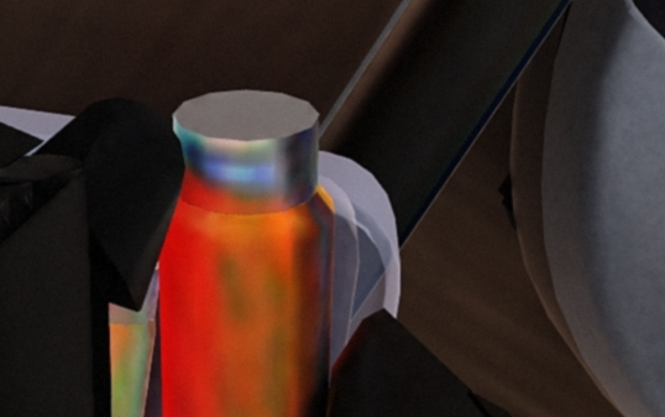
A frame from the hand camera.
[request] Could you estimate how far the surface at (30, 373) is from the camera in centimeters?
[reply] 8.7
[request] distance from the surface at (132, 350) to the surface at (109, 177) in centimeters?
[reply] 7.2
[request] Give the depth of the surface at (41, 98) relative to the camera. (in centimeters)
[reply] 19.8
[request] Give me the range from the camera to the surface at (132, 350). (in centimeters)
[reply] 16.3
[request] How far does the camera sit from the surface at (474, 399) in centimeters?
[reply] 10.6
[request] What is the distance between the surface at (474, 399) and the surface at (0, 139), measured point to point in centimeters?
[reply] 4.3
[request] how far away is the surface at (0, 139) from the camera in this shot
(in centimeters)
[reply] 9.2
